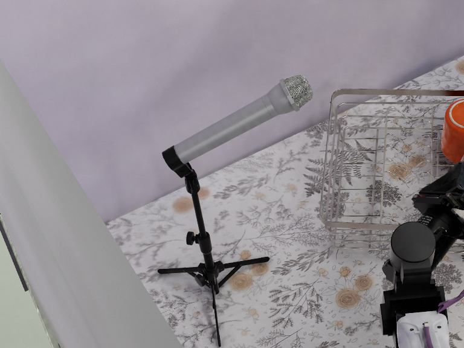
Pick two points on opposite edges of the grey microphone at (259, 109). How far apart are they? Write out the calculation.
True span ≈ 21.6 cm
Opposite edges: (175, 152), (310, 84)
Span in pixels = √((310 − 175)² + (152 − 84)²) = 151 px
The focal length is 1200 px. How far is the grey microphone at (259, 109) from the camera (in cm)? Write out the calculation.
Depth = focal length × true span / span in pixels = 1200 × 21.6 / 151 = 171.7 cm
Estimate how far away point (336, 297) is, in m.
1.969
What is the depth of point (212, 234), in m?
2.083
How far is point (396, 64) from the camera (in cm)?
224.3
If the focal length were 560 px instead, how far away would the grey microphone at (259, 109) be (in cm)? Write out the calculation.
Depth = focal length × true span / span in pixels = 560 × 21.6 / 151 = 80.1 cm
